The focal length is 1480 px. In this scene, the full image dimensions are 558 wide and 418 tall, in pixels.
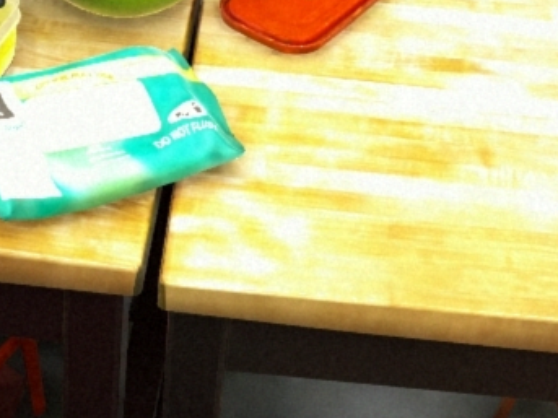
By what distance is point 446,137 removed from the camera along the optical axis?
136.4cm

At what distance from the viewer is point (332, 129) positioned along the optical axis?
4.457 ft

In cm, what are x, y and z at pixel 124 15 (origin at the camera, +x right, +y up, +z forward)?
(-14.9, 18.6, 141.3)

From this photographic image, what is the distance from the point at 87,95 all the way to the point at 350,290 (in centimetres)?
28.8

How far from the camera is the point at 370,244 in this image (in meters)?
1.25

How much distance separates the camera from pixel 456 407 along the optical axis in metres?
2.39

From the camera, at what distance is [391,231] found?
126.7cm

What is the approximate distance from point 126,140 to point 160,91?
0.07m

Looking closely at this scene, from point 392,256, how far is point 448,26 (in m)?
0.34

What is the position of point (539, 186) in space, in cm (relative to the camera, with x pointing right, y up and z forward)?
(23.3, 2.0, 132.6)

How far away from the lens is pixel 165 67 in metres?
1.33

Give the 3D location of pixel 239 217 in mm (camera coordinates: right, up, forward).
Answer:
(-33, -7, 1264)

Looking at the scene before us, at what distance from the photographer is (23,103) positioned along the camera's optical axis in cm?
126.9

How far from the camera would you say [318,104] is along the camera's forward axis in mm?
1382

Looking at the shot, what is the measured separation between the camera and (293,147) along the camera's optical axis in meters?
1.34

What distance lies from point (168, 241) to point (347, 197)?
0.547 feet
